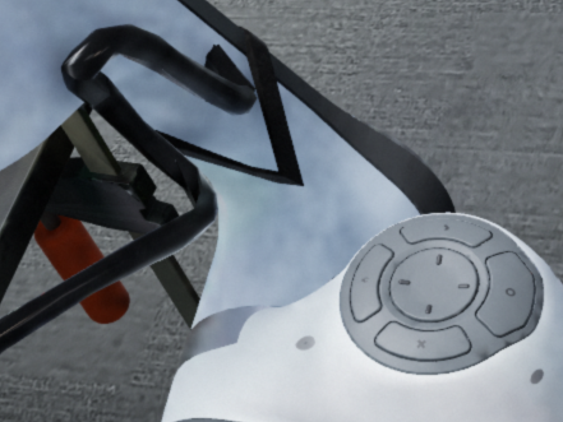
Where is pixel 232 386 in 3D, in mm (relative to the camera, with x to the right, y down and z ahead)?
(-18, 66, 605)

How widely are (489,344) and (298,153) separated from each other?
5.59 inches

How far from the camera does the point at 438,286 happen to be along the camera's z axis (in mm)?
560

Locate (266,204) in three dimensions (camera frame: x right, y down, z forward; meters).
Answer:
(-0.006, -0.003, 0.662)

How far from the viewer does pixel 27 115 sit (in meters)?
0.505

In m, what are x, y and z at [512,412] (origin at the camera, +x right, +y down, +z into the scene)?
(0.080, 0.070, 0.554)

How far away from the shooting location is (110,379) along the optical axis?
1.693 metres

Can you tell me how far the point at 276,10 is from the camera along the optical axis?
196.2 cm

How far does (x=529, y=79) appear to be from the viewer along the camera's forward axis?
178.2 centimetres

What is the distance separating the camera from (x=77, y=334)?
174.1 cm

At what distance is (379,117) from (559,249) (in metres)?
0.288

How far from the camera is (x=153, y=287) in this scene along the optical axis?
175.1cm

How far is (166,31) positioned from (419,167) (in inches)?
5.67

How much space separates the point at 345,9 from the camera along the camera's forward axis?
1931 millimetres

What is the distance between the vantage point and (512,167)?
67.42 inches
